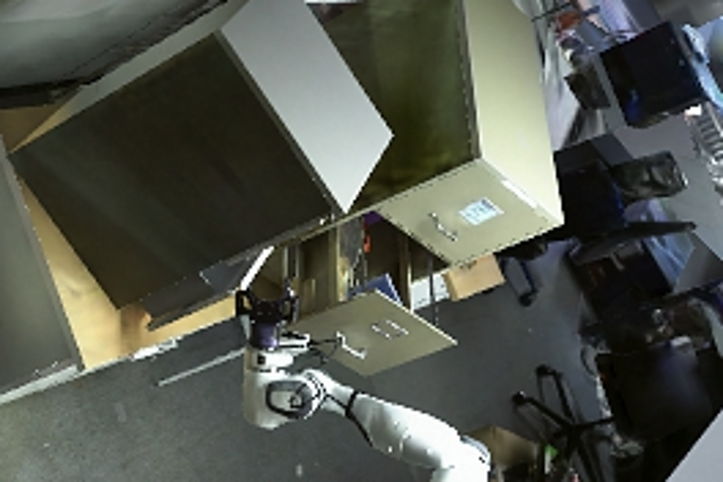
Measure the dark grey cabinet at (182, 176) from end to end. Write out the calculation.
Real span ≈ 76.5 cm
Endpoints: (74, 248), (347, 67)
Apparent span = √((347 − 74)² + (248 − 67)²) = 328 px
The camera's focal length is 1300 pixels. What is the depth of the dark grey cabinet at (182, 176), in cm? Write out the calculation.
Distance from the camera = focal length × real span / apparent span = 1300 × 76.5 / 328 = 303.2 cm
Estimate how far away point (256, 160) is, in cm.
275.7
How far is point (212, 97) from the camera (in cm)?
273.1
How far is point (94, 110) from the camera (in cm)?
286.6
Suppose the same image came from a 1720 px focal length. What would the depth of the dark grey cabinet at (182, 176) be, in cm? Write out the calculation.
Distance from the camera = focal length × real span / apparent span = 1720 × 76.5 / 328 = 401.2 cm
